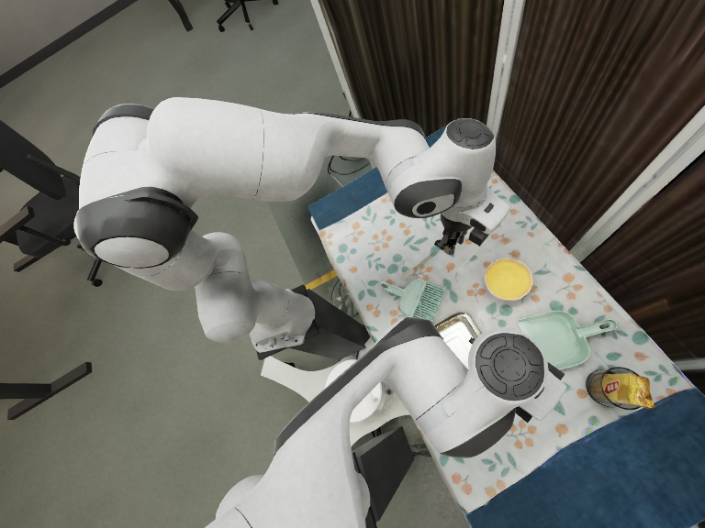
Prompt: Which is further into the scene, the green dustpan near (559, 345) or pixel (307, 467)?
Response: The green dustpan near (559, 345)

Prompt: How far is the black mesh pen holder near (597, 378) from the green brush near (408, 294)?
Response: Approx. 483 millimeters

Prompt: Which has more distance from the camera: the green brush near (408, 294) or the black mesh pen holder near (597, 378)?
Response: The green brush

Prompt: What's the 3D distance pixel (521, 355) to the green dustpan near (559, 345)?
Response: Approx. 565 millimeters

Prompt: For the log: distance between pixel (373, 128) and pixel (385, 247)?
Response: Approx. 524 millimeters

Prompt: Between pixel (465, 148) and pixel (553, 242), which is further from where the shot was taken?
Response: Pixel (553, 242)

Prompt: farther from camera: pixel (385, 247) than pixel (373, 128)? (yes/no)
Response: Yes

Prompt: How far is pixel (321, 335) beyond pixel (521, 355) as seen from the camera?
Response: Approx. 725 millimeters

